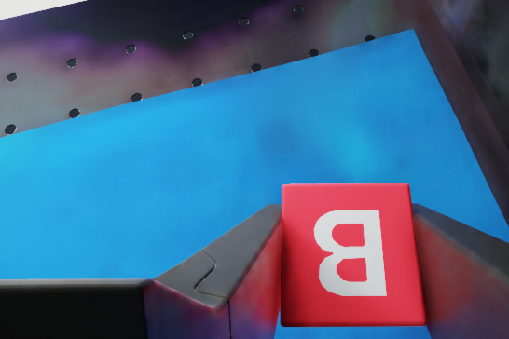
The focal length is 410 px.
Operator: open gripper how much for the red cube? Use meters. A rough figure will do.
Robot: 0.03
